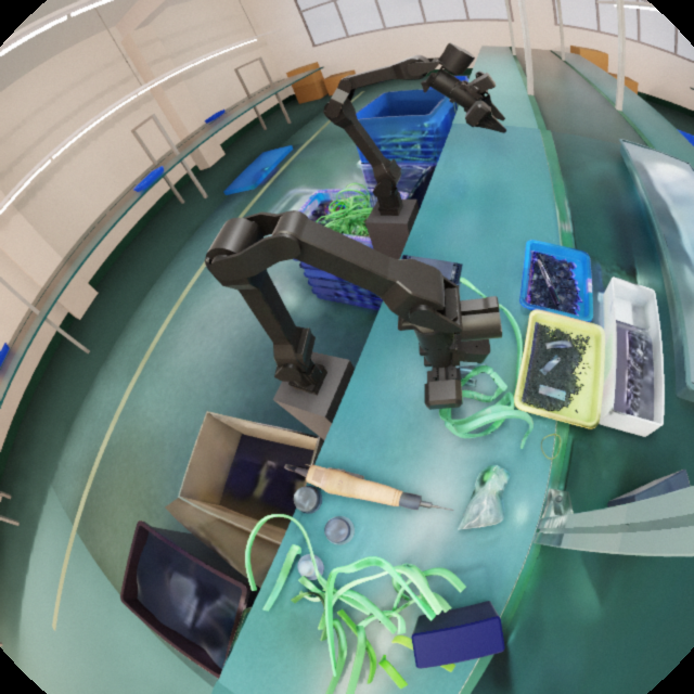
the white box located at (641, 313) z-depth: 520mm
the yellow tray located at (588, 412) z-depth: 471mm
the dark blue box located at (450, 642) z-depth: 278mm
